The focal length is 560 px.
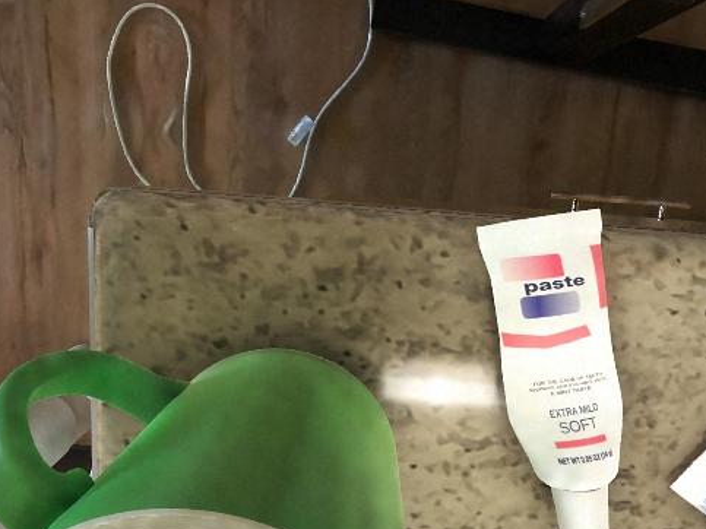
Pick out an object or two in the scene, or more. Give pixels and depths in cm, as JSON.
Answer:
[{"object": "green cup", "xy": [313, 490], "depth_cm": 9.8}]

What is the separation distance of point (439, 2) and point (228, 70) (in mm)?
372

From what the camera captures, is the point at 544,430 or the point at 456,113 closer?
the point at 544,430

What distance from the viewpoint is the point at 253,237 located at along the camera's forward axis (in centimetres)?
17.7

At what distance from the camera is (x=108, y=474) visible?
0.345 feet

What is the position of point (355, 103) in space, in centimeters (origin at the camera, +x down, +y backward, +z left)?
(-28.0, -99.7, -0.5)

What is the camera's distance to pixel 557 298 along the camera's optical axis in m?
0.169

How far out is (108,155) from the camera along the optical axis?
1025 mm

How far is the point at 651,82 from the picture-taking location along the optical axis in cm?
88.1

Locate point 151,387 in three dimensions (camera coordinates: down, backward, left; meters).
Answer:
(0.032, -0.145, 0.052)

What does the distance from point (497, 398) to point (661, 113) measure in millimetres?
986

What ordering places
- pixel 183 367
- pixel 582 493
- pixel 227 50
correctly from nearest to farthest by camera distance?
1. pixel 582 493
2. pixel 183 367
3. pixel 227 50

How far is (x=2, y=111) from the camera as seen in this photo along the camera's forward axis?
1019 mm

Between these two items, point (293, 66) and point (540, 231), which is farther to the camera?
point (293, 66)

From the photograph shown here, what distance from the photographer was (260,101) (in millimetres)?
1002

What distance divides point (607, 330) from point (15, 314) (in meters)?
1.158

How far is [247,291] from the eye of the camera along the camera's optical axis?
18.0 centimetres

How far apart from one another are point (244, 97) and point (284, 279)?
88.9 cm
